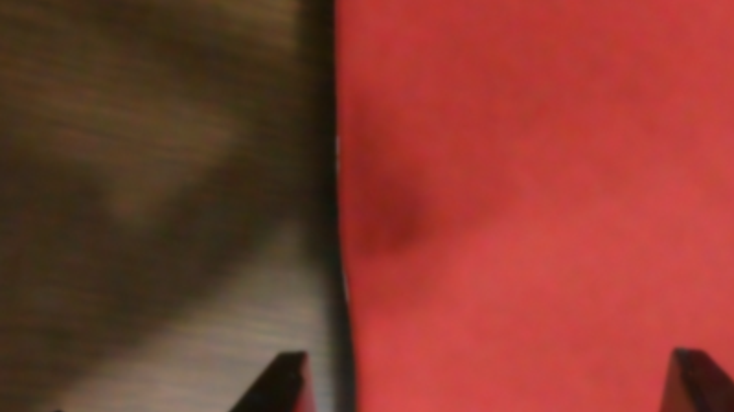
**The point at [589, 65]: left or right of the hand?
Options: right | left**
right

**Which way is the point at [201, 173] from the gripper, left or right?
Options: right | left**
left

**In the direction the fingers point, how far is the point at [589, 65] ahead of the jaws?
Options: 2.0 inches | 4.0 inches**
2.0 inches

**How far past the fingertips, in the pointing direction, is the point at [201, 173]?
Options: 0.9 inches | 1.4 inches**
1.4 inches

